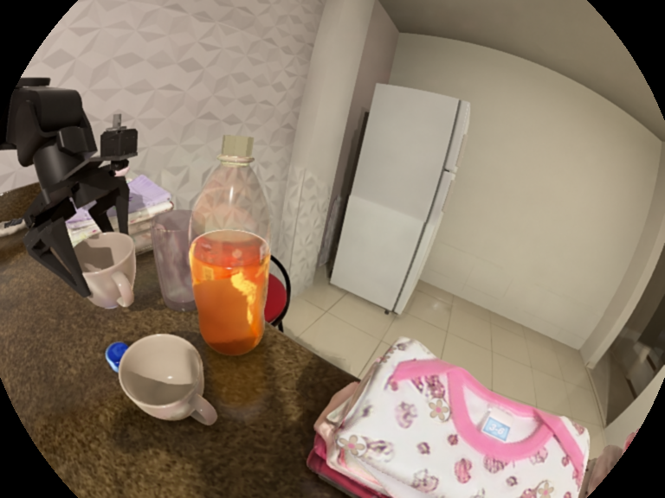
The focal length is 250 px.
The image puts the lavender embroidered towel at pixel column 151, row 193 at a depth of 39.6 cm.
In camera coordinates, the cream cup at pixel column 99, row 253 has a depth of 18.9 cm.
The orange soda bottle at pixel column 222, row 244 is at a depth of 18.1 cm.
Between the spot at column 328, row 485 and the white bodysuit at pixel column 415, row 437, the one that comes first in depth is the white bodysuit at pixel column 415, row 437.
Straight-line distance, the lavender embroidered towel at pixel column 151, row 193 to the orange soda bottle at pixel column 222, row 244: 37.0 cm.
